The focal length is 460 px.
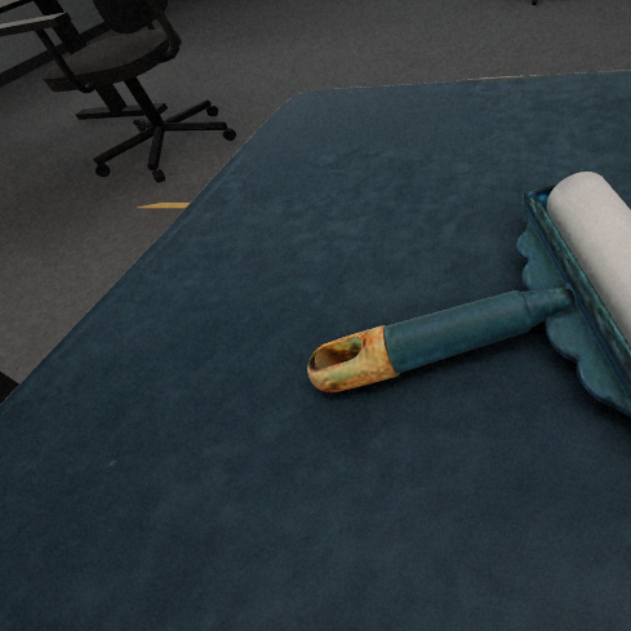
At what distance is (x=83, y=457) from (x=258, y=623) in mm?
150

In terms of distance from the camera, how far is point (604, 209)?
0.230 m

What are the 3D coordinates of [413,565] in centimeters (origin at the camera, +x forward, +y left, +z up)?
(21.9, -5.0, -10.2)

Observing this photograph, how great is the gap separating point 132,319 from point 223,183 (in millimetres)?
167

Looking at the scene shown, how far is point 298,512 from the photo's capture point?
10.06 inches

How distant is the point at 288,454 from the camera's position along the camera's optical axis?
0.906 ft

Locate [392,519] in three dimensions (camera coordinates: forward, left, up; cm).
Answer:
(23.4, -4.3, -8.9)

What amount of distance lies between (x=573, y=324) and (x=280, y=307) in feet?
0.655

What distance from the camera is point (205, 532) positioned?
0.270 meters

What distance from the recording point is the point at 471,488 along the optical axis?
0.225 m

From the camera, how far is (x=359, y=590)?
22.4cm

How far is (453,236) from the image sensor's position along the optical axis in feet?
1.069

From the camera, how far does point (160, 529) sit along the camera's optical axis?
0.282m

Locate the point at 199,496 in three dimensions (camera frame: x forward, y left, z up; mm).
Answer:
(284, 48, -83)

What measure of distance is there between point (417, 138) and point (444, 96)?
3.62 inches

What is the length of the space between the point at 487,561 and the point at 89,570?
189 mm

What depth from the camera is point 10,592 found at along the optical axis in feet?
0.968

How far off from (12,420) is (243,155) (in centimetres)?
29.6
